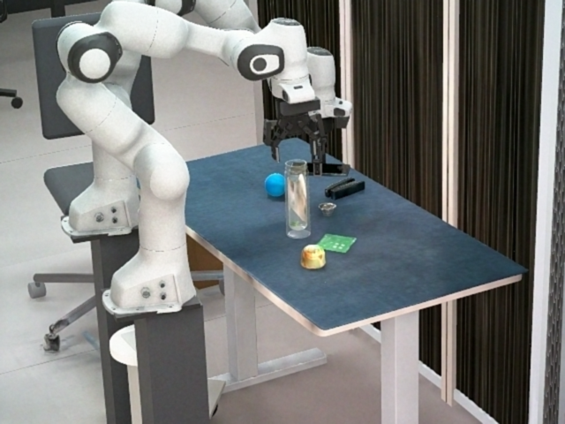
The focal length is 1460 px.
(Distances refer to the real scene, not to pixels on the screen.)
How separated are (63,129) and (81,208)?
119.8 centimetres

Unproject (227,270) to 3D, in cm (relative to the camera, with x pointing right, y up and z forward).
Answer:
(-16.7, -17.8, 442.7)

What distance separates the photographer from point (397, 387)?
3631mm

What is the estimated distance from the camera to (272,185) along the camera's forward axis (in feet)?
13.309

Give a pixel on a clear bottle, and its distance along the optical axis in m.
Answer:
(293, 202), 3.776 m

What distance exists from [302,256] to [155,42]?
0.722 m

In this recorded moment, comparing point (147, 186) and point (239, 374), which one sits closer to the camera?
point (147, 186)

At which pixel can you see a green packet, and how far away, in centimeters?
[341,240], 378.0 centimeters

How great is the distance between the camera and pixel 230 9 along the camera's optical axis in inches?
146.68

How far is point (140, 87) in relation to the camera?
505.3 centimetres

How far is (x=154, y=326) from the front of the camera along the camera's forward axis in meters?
3.453

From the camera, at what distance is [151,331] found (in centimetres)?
345.5

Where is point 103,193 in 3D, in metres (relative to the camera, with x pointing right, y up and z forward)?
(-0.473, 0.048, 3.859)

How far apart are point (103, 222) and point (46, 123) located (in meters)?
1.202

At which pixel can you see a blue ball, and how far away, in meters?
(274, 184), 4.055 meters

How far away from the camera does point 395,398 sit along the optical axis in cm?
364.2

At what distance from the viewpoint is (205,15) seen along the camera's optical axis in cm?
373.7

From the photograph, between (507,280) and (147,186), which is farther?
(507,280)

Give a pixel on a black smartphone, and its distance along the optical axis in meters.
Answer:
[342,170], 3.958 meters

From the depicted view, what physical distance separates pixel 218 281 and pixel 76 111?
82.06 inches

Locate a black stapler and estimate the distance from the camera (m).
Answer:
(342, 189), 4.057 m

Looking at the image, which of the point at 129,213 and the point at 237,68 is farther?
the point at 129,213
